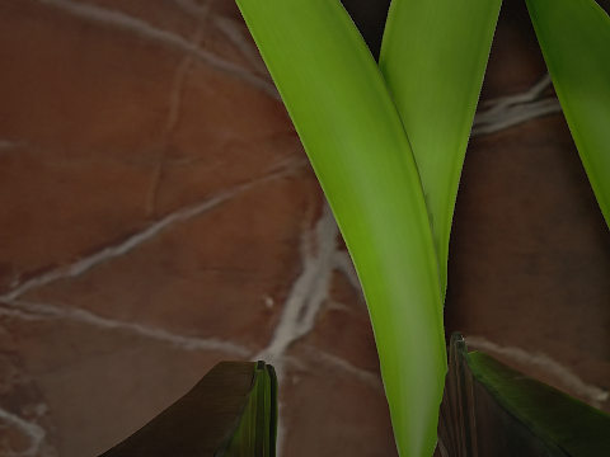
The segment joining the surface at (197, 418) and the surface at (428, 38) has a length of 81 mm.
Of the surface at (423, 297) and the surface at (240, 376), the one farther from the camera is the surface at (423, 297).
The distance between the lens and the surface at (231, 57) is 147 mm.
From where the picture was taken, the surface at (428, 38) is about 126 mm away.
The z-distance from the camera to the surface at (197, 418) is 67 mm.
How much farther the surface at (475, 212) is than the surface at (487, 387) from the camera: 80 mm.
